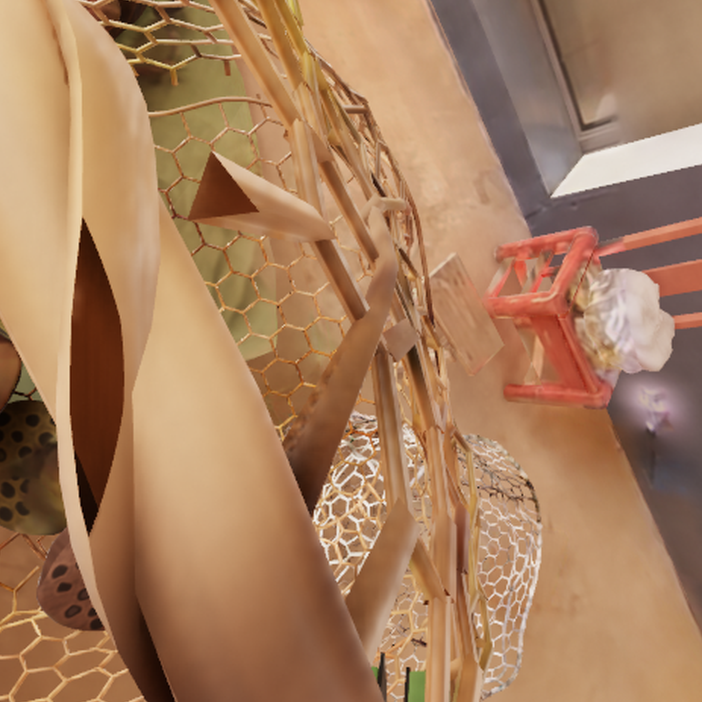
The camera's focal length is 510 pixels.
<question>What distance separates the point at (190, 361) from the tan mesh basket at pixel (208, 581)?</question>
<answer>about 7 millimetres</answer>
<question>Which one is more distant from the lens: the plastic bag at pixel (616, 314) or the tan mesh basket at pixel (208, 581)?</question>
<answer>the plastic bag</answer>
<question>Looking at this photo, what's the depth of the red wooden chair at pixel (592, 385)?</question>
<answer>about 1231 millimetres</answer>
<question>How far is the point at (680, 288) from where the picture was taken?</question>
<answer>about 1125 millimetres</answer>
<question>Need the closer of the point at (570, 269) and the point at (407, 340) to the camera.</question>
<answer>the point at (407, 340)</answer>
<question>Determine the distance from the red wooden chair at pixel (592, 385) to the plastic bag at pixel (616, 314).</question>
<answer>about 230 millimetres</answer>
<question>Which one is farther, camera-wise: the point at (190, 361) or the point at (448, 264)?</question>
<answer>the point at (448, 264)</answer>
